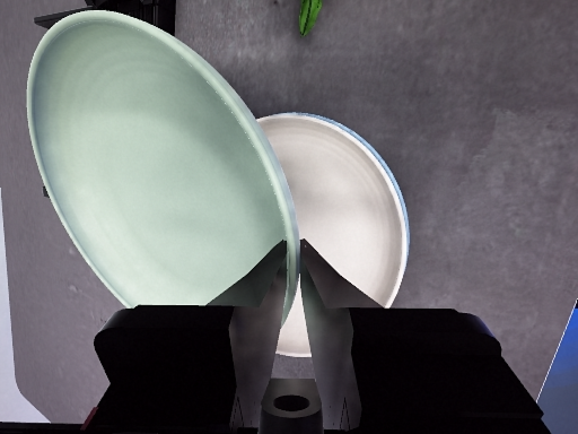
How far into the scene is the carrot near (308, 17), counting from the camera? 21.3 cm.
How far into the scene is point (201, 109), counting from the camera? 14.0 cm.
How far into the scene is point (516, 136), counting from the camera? 19.0 cm.
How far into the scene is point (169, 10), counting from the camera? 29.0 cm.
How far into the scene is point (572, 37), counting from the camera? 17.2 cm.
